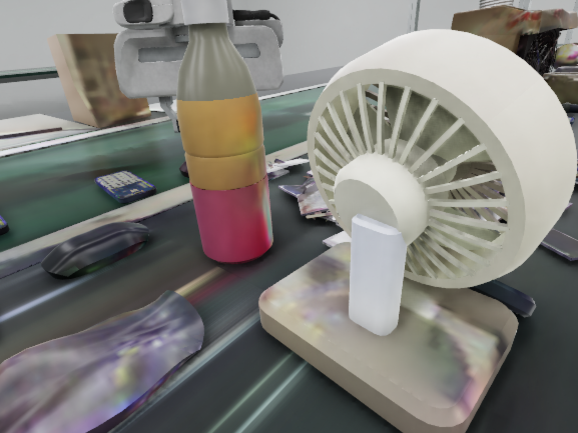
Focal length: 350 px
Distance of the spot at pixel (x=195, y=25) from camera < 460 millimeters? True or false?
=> True.
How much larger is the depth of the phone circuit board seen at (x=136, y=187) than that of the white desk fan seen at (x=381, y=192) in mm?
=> Around 308 millimeters.
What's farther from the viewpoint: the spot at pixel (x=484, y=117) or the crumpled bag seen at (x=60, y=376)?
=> The crumpled bag seen at (x=60, y=376).
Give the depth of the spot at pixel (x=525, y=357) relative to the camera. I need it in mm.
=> Around 199 millimeters.
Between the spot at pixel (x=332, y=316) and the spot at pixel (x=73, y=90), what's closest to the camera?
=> The spot at pixel (x=332, y=316).
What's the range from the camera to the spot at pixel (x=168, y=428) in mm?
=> Around 173 millimeters.
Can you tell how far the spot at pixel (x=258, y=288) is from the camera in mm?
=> Around 269 millimeters.
